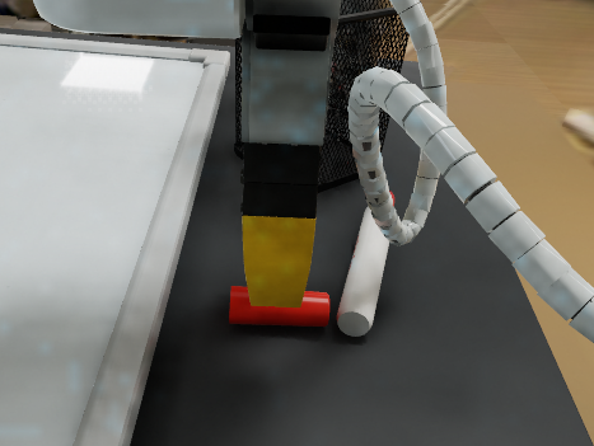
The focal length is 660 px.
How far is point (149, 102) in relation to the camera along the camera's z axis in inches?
18.22

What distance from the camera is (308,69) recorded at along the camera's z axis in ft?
0.701

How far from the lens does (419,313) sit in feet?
1.023

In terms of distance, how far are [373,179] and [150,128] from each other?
22.7 cm

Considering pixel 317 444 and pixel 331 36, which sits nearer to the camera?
pixel 331 36

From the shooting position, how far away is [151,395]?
255mm

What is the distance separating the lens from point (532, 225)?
0.154m

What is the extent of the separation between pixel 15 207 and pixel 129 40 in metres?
0.302

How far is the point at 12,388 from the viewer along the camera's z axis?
0.784ft

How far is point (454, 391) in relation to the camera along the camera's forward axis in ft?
0.892

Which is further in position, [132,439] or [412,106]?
[132,439]

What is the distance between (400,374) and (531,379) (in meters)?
0.056

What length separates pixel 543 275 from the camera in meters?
0.151

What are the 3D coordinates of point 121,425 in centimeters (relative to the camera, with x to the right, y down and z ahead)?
(-6.0, 7.0, 22.5)

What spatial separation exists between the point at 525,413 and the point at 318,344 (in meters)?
0.088

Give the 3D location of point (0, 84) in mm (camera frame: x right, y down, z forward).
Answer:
(-211, -99, 466)

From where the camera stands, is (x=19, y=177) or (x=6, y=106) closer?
(x=19, y=177)
